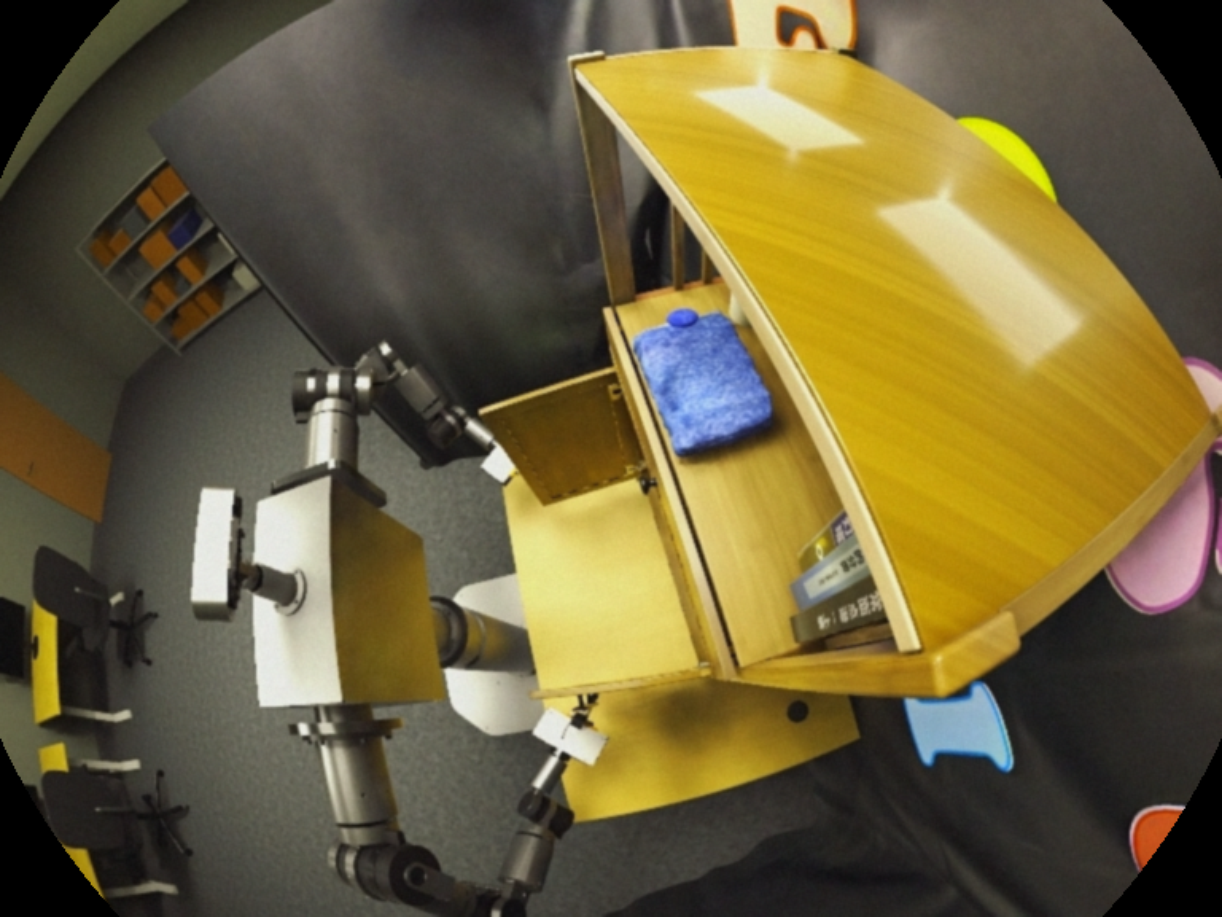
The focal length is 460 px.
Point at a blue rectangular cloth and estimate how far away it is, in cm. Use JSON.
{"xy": [719, 405], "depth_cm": 53.7}
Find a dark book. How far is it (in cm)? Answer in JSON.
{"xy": [829, 612], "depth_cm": 34.8}
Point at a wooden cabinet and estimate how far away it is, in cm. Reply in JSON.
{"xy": [1033, 437], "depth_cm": 13.6}
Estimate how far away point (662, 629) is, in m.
1.157
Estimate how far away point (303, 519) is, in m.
0.557
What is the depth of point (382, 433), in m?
2.470
